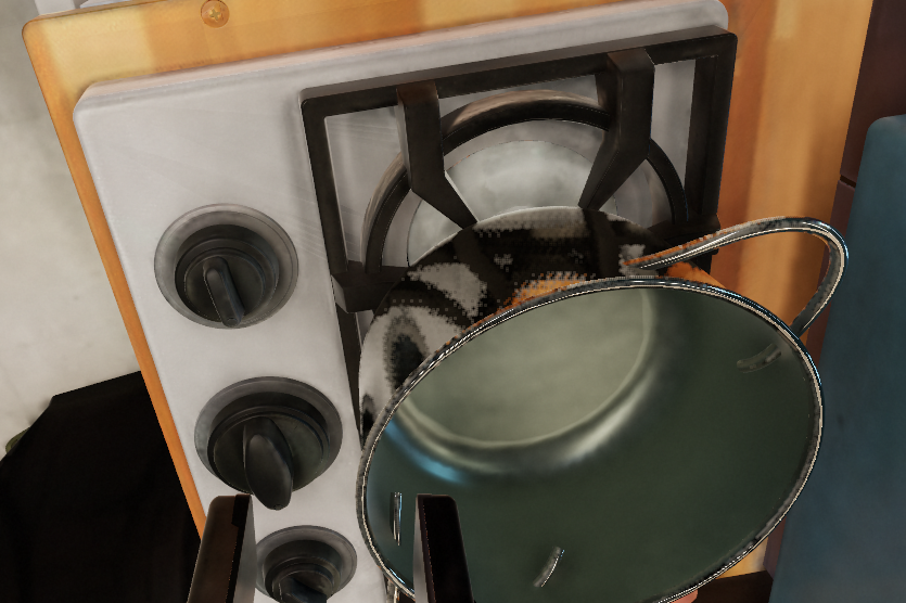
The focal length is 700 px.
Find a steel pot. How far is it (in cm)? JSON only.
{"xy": [615, 375], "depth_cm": 25.9}
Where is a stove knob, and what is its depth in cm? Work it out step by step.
Location: (292, 456)
Edge pixels: (217, 414), (319, 473)
Size in the image = sqrt((319 - 217)**2 + (473 - 414)**2) = 118 px
Real size ~ 4.8 cm
Distance from the camera = focal length * real size / size in the image = 700 * 4.8 / 118 = 28.5 cm
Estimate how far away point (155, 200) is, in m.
0.237
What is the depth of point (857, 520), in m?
0.236
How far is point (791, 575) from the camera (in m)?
0.286
